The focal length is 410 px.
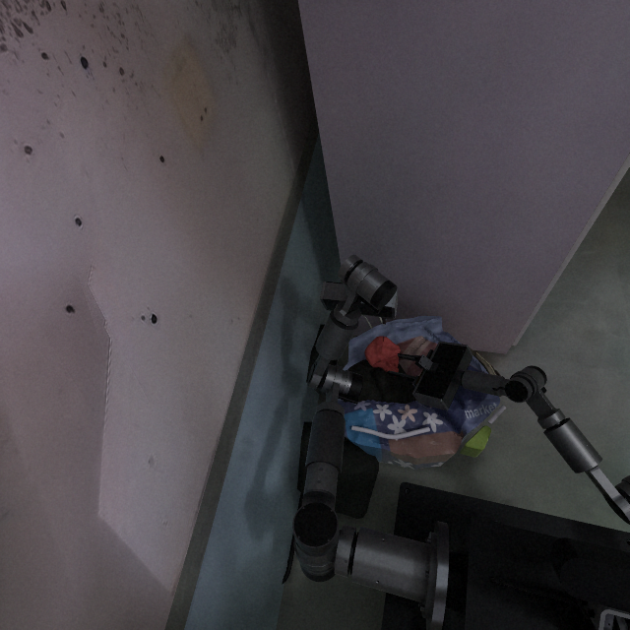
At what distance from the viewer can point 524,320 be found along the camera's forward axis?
1216 millimetres

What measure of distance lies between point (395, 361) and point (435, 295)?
0.243 meters

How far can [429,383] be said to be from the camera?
0.955 metres

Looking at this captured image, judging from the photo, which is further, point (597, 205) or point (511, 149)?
point (597, 205)

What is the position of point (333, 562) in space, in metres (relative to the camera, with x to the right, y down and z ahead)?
(0.030, 0.401, 0.657)

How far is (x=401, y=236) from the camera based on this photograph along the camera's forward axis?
3.311ft

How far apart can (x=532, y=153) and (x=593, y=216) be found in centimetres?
22.1

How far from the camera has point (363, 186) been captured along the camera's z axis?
893 millimetres

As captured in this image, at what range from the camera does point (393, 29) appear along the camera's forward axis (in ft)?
2.004

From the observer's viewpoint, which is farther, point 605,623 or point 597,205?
point 597,205

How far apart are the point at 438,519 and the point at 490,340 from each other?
65.1cm

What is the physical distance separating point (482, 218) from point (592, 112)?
10.98 inches

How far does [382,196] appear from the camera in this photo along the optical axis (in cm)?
90.6

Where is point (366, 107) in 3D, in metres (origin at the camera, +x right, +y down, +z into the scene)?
(0.093, -0.373, 0.730)

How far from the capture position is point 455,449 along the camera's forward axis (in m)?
1.018

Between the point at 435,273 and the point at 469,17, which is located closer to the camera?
the point at 469,17

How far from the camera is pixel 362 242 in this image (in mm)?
1061
